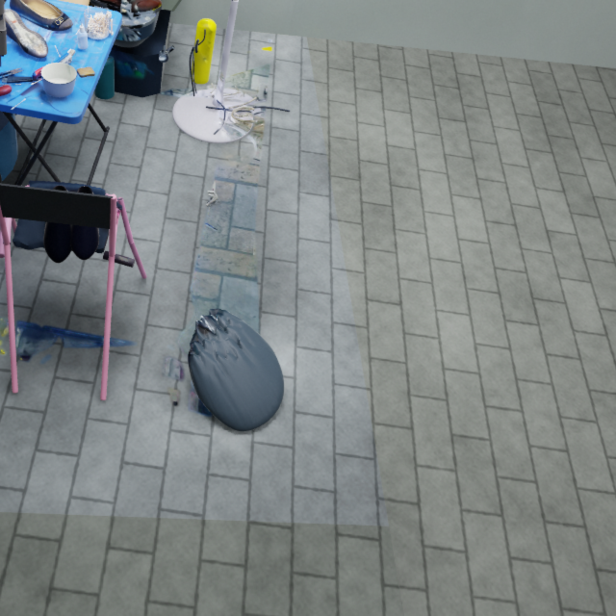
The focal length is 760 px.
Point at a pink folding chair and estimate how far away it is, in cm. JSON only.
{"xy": [30, 203], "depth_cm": 203.8}
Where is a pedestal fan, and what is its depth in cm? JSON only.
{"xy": [194, 117], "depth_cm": 320.3}
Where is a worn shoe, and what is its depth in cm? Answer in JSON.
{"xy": [29, 41], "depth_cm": 253.8}
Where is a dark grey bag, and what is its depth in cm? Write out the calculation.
Position in the image: (235, 374)
Edges: (193, 332), (275, 413)
Size in pixels = √((275 - 193)² + (413 - 332)²) = 115 px
True size ≈ 36.1 cm
Distance = focal length × true size / size in pixels = 760 × 36.1 / 115 = 238.6 cm
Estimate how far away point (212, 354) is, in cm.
237.6
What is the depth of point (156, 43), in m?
3.21
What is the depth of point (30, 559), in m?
2.03
